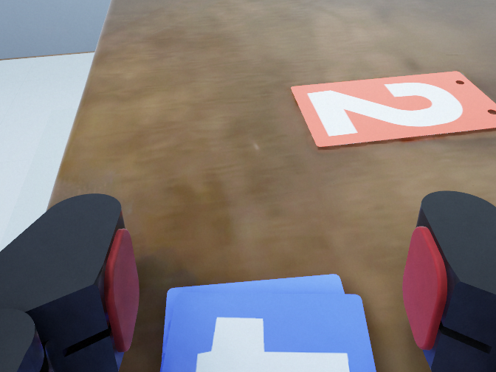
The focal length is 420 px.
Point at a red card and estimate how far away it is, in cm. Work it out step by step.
Position in the image: (416, 97)
Endpoints: (303, 116), (490, 99)
Span in the image = √((490 - 303)² + (116 - 99)²) = 188 px
Real span ≈ 14.0 cm
Depth = focal length × real span / span in the image = 420 × 14.0 / 188 = 31.3 cm
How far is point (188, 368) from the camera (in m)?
0.155
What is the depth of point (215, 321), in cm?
16.9
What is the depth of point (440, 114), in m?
0.292
